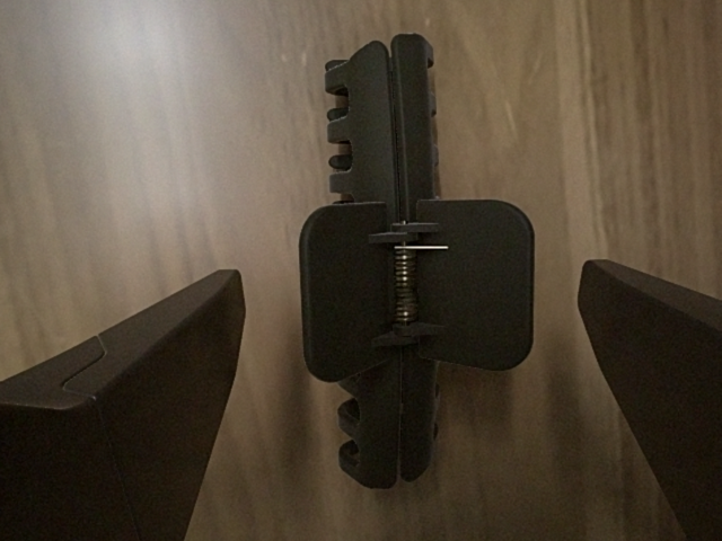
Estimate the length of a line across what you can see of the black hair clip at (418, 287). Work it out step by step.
Real size ≈ 10.1 cm
Endpoints: (407, 33), (426, 468)
Size in pixels = √((426 - 407)² + (468 - 33)²) = 435 px
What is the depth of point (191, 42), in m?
0.144
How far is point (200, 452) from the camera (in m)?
0.089
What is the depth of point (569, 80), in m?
0.157
